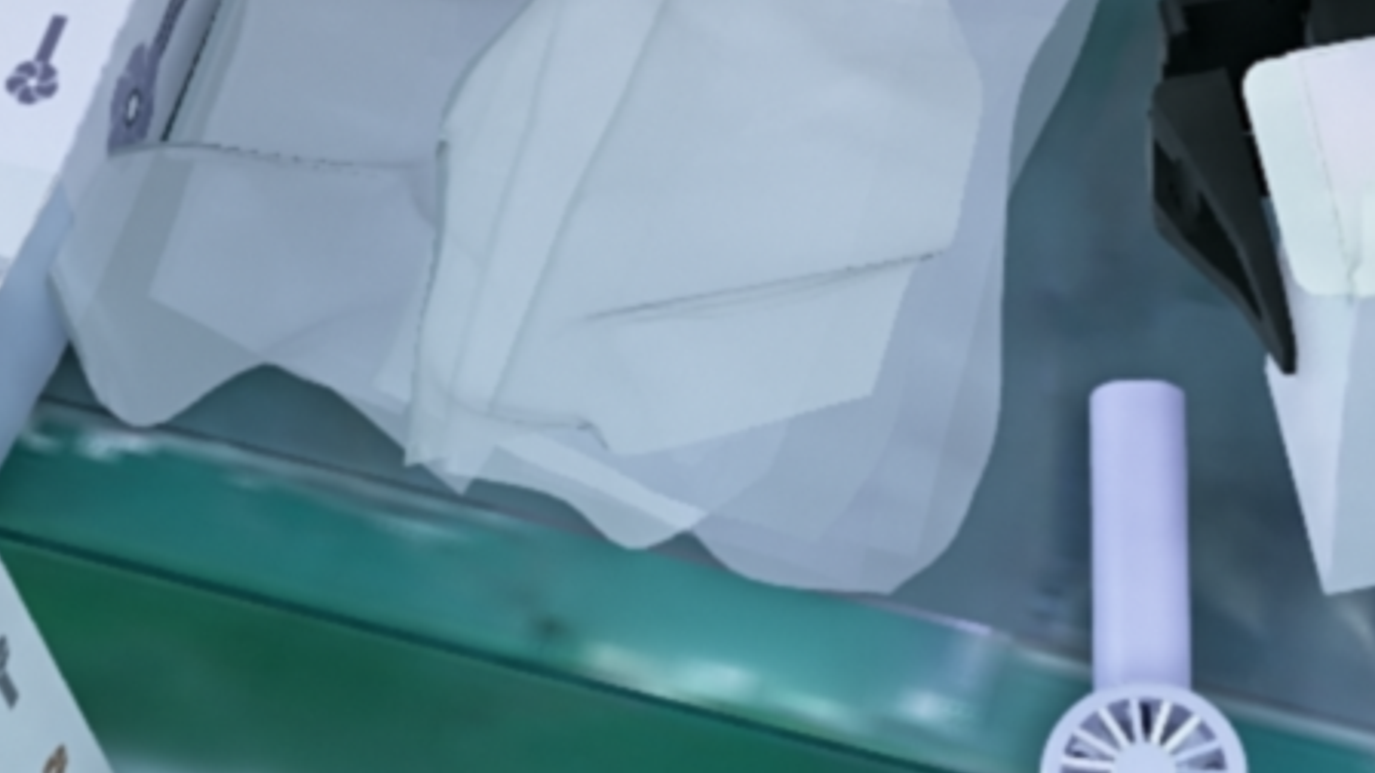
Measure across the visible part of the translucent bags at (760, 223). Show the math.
Physical size ~ 15.0 cm
Opposite edges: (436, 189), (951, 244)
Size in the image = sqrt((951 - 436)**2 + (244 - 189)**2) = 518 px
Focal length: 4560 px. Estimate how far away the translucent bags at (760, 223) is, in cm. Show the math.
Depth = focal length * physical size / size in the image = 4560 * 15.0 / 518 = 132.0 cm
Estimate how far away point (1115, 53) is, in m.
1.42
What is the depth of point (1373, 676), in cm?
131.5
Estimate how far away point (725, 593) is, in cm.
133.7
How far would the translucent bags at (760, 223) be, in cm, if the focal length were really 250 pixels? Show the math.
Depth = focal length * physical size / size in the image = 250 * 15.0 / 518 = 7.2 cm
